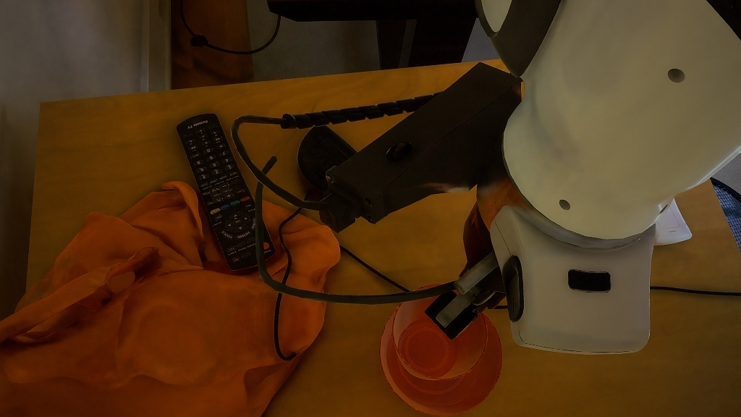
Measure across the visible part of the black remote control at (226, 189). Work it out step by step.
Actual size ≈ 4.9 cm
Edge pixels: (202, 199), (245, 183)
Size in pixels = √((245 - 202)² + (199 - 183)²) = 46 px
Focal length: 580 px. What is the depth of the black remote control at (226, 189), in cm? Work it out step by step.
Distance from the camera = focal length × actual size / size in pixels = 580 × 4.9 / 46 = 61.8 cm
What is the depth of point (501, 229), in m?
0.297
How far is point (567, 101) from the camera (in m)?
0.228
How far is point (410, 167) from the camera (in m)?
0.330
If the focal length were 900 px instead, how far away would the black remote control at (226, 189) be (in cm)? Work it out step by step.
Distance from the camera = focal length × actual size / size in pixels = 900 × 4.9 / 46 = 95.9 cm
